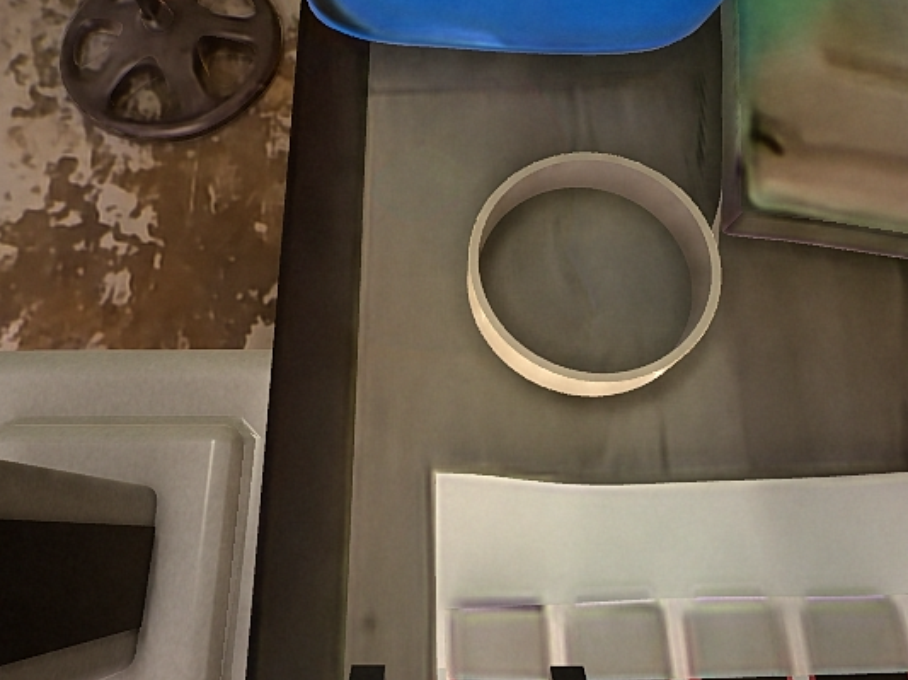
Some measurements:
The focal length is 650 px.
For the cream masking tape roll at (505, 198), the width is 8.3 cm.
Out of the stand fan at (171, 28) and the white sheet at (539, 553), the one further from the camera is the stand fan.
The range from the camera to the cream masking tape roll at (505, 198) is 22.8 cm.
